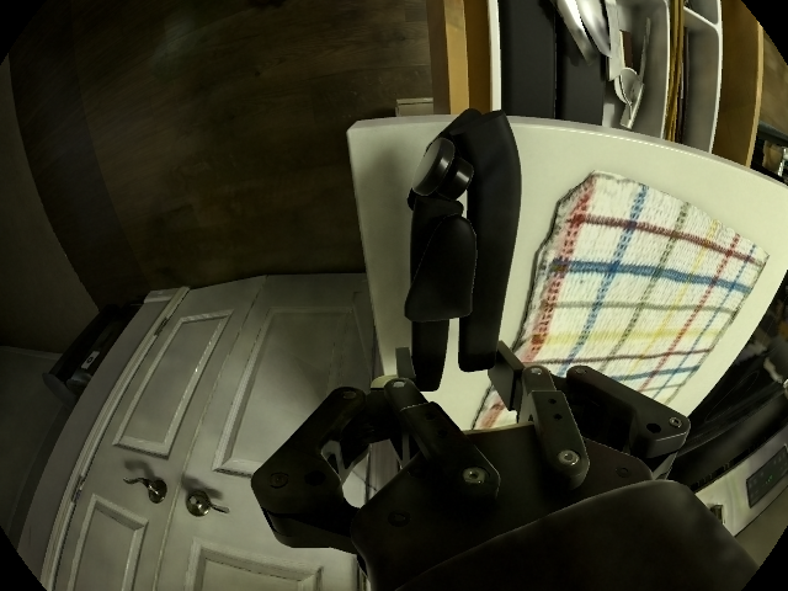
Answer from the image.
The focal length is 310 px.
Query: Could you work out the distance between the can opener at (478, 272) and the chopsticks at (674, 102)?
Result: approx. 0.341 meters
Query: From the camera's point of view, is the pantry door at (166, 419) or the chopsticks at (674, 102) farther away?
Result: the pantry door
Query: Would a 0.016 meters slot accommodate the can opener at (478, 272) widthwise?
Result: nope
